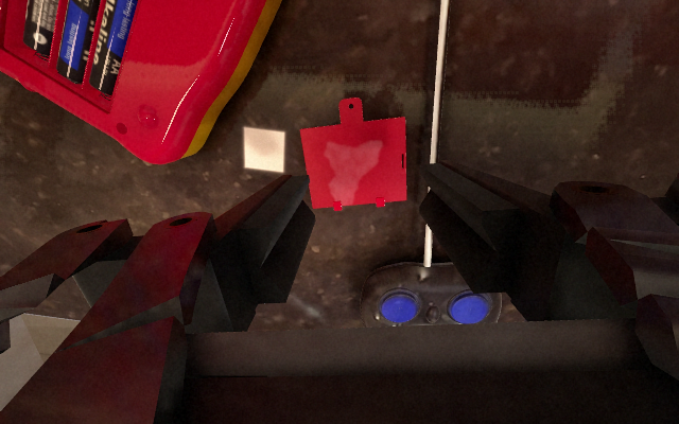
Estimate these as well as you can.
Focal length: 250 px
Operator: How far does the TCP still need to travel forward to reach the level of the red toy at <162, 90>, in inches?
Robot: 0.4 inches
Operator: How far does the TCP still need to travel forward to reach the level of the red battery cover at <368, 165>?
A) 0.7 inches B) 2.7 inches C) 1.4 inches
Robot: C
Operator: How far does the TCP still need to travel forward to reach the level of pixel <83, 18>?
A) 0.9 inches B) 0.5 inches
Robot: B
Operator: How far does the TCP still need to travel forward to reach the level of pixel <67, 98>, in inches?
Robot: 0.4 inches
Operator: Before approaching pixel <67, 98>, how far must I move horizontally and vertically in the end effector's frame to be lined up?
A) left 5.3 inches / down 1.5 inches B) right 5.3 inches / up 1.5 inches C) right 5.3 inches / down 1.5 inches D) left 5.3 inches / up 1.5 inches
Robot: D
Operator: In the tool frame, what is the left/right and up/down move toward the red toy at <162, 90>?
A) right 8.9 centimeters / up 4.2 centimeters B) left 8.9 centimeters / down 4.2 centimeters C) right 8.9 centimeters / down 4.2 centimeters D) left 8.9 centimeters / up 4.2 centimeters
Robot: D
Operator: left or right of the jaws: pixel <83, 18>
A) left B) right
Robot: A
